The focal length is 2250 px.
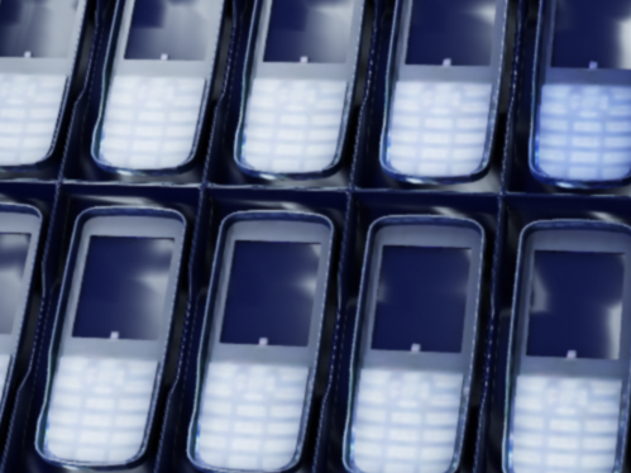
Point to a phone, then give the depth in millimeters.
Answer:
(119, 382), 960 millimeters

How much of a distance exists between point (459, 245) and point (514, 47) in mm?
102

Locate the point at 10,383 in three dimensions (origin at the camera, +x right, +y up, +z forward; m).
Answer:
(-0.130, -0.063, 0.964)

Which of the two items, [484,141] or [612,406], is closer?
[612,406]

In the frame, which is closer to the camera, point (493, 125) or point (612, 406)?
point (612, 406)

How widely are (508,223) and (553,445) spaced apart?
10.6cm

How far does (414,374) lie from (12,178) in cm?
20.6

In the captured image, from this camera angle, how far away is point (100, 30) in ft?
3.432

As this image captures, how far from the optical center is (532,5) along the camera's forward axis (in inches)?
40.04

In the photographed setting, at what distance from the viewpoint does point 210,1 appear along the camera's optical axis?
3.436 feet

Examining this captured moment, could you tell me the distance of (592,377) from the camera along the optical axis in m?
0.927

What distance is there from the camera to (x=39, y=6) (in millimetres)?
1062

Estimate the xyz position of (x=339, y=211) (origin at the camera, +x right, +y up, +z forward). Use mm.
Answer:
(10, 11, 984)

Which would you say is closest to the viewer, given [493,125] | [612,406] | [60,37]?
[612,406]

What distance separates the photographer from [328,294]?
96.2cm

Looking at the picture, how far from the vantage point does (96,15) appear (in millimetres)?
1046

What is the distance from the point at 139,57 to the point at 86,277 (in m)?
0.113

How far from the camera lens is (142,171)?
1.003 metres
